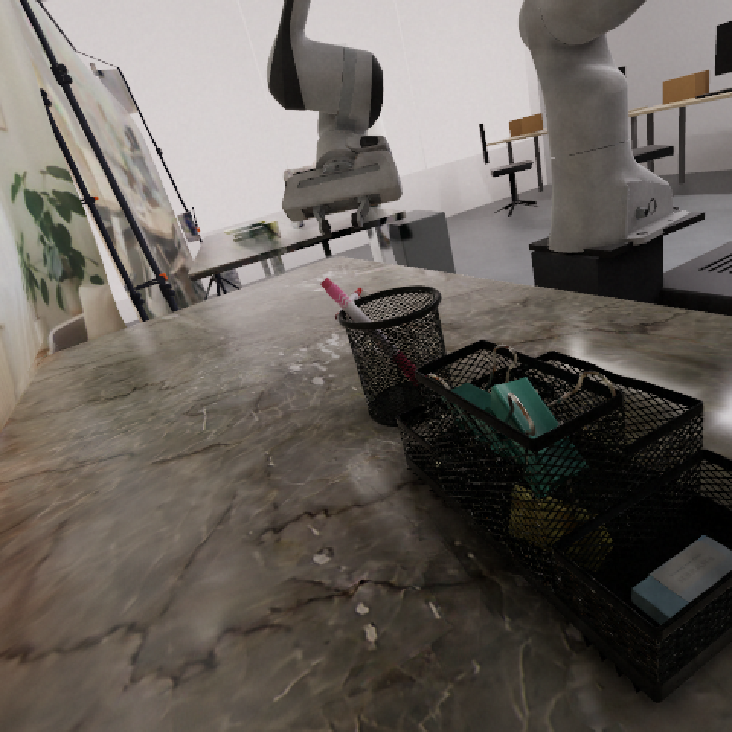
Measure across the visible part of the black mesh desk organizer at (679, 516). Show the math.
Real size ~ 12.3 cm
Edges: (515, 571), (688, 396)
Size in pixels = sqrt((688 - 515)**2 + (571 - 396)**2) = 246 px
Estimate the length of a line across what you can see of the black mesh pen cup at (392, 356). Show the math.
Real size ~ 7.7 cm
Edges: (357, 369), (443, 340)
Size in pixels = sqrt((443 - 357)**2 + (369 - 340)**2) = 91 px
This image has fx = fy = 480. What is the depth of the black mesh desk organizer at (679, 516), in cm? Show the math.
Depth = focal length * real size / size in pixels = 480 * 12.3 / 246 = 24.0 cm
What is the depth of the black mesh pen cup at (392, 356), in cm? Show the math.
Depth = focal length * real size / size in pixels = 480 * 7.7 / 91 = 40.6 cm
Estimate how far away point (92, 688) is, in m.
0.25
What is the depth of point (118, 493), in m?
0.42
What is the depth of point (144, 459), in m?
0.47
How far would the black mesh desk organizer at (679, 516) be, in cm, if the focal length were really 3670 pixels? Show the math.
Depth = focal length * real size / size in pixels = 3670 * 12.3 / 246 = 183.5 cm
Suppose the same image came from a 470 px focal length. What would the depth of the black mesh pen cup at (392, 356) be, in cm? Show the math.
Depth = focal length * real size / size in pixels = 470 * 7.7 / 91 = 39.8 cm
